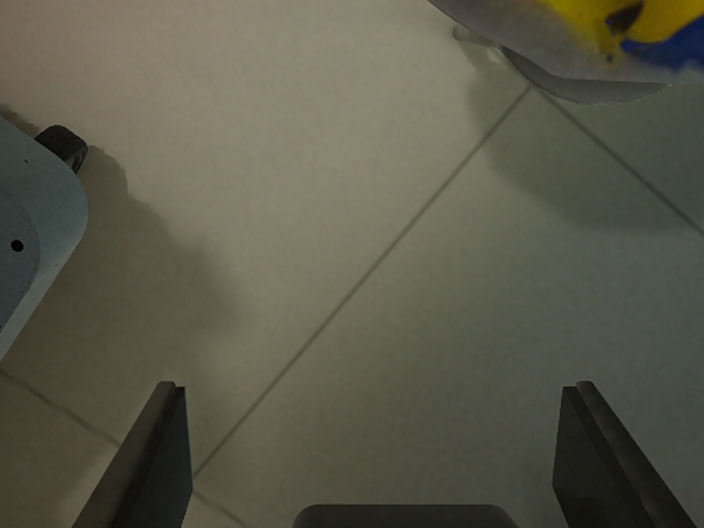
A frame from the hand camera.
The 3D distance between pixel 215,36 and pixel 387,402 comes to 61 cm.
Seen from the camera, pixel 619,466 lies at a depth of 14 cm.
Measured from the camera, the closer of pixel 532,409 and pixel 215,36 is pixel 215,36.
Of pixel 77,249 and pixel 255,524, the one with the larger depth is pixel 255,524.
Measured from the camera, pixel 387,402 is 120 cm away.
